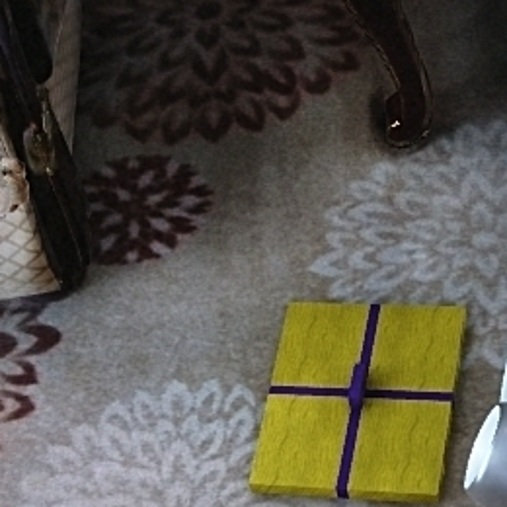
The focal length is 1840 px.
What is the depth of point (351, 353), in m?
2.409
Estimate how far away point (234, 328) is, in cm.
251.5
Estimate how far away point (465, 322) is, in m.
2.412
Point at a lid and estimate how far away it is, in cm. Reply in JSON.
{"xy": [365, 367], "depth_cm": 236.4}
